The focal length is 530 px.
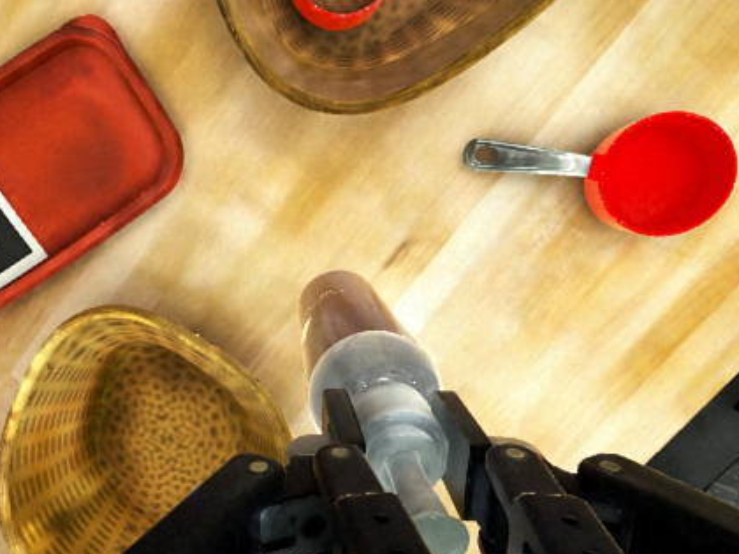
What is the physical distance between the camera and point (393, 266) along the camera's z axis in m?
0.38

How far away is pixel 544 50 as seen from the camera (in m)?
0.38

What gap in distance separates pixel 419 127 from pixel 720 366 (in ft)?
0.93

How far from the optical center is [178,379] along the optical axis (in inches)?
14.13

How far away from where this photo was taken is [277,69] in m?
0.29

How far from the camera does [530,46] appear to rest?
1.222 ft

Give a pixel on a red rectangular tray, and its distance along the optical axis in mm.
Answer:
(81, 157), 327 mm

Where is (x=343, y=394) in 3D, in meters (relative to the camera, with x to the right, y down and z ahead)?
(-0.011, 0.036, 0.156)

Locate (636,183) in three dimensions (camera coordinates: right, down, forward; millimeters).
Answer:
(163, -57, 390)

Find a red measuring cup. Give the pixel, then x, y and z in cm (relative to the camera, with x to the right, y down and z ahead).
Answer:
(690, 180), at (19.4, -5.7, 38.8)

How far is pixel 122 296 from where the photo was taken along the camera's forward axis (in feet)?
1.14

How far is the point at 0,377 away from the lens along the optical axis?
340 mm

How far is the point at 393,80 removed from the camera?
12.39 inches
